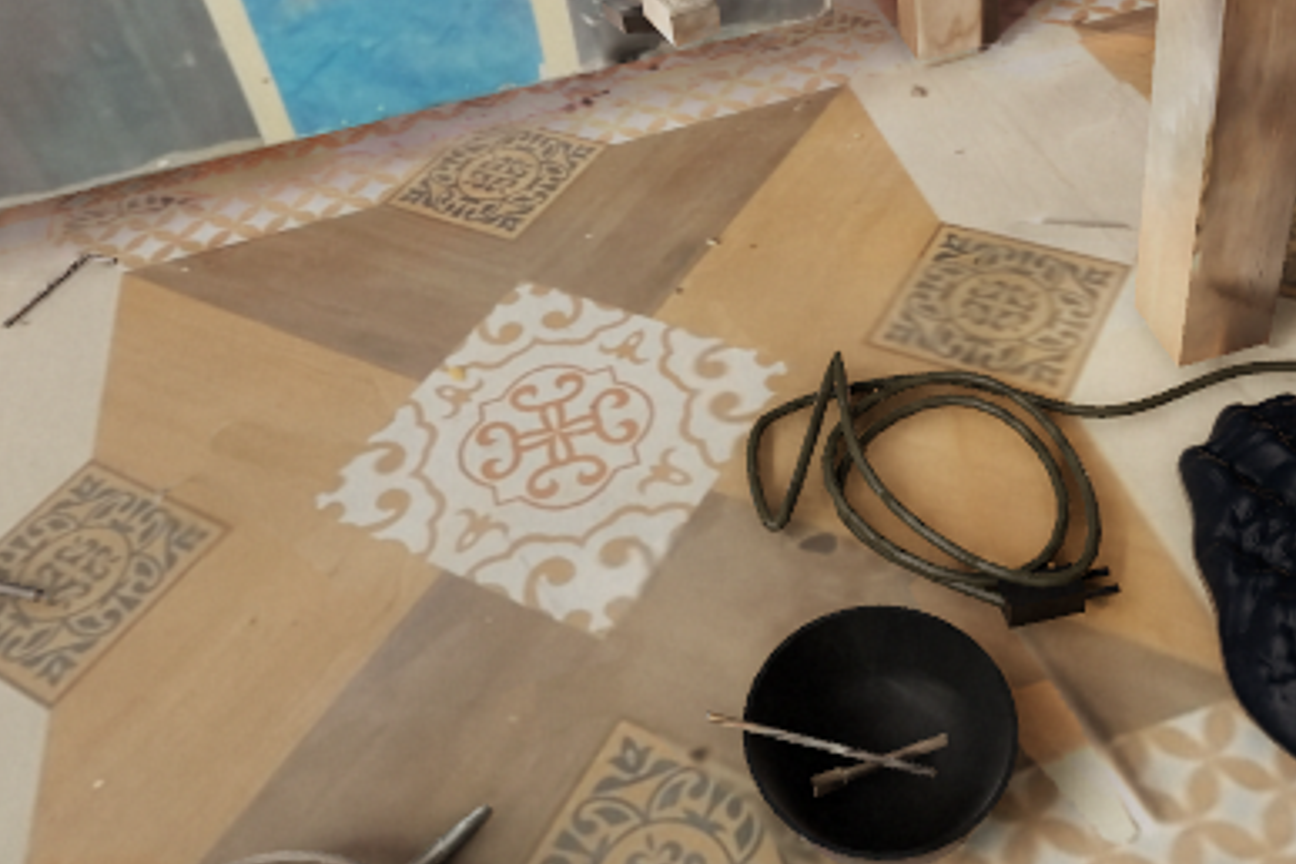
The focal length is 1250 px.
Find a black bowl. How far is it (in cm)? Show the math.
Location: (899, 674)
Endpoints: (786, 639), (977, 830)
Apparent size = √((977 - 786)² + (830 - 639)²) = 270 px
Physical size ≈ 10.2 cm
Depth = focal length · physical size / apparent size = 1250 · 10.2 / 270 = 47.2 cm
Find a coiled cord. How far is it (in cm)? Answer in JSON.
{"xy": [1033, 584], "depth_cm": 53.0}
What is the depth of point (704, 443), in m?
0.635
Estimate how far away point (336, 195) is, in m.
0.844
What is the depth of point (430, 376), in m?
0.698
